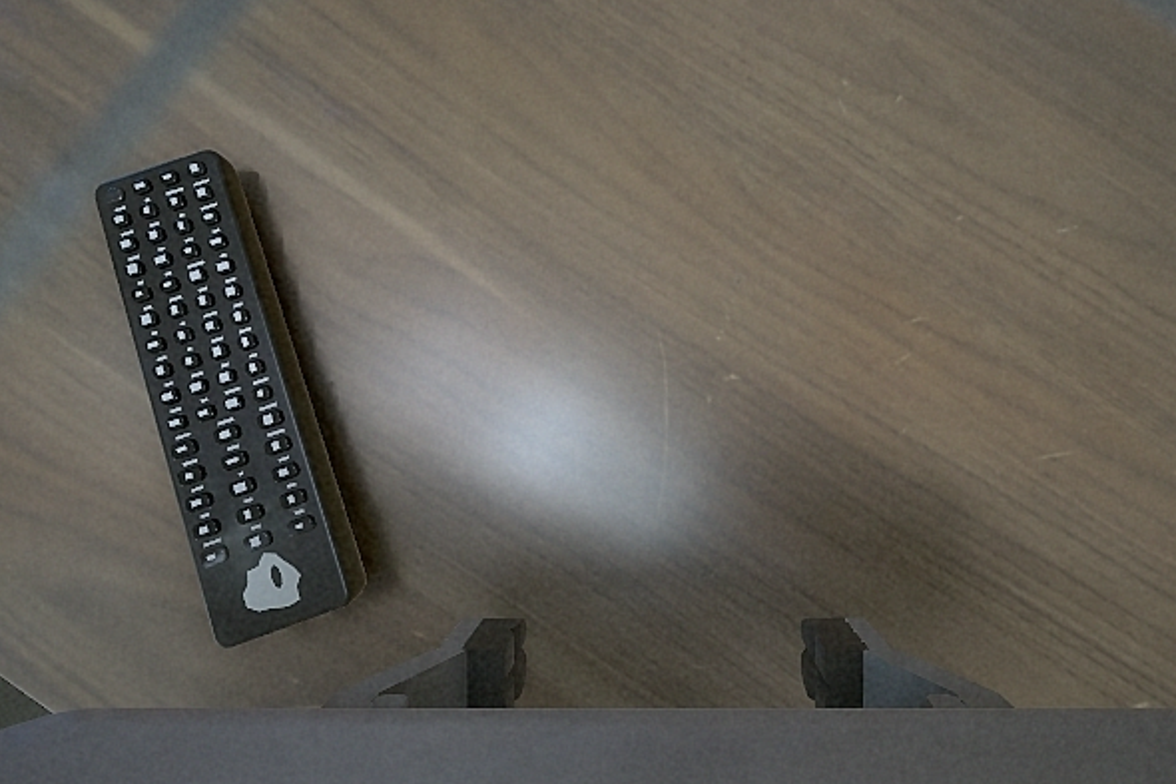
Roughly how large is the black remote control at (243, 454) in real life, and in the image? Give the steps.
True size ≈ 16.4 cm
Edge pixels: (154, 165), (295, 623)
Apparent size = sqrt((295 - 154)^2 + (623 - 165)^2) = 479 px
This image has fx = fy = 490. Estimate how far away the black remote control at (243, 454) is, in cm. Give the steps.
Distance from the camera = focal length * true size / apparent size = 490 * 16.4 / 479 = 16.8 cm
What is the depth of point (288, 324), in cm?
18.7
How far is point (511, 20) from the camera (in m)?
0.194
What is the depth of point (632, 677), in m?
0.182
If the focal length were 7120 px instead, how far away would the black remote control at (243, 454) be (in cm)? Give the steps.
Distance from the camera = focal length * true size / apparent size = 7120 * 16.4 / 479 = 243.8 cm
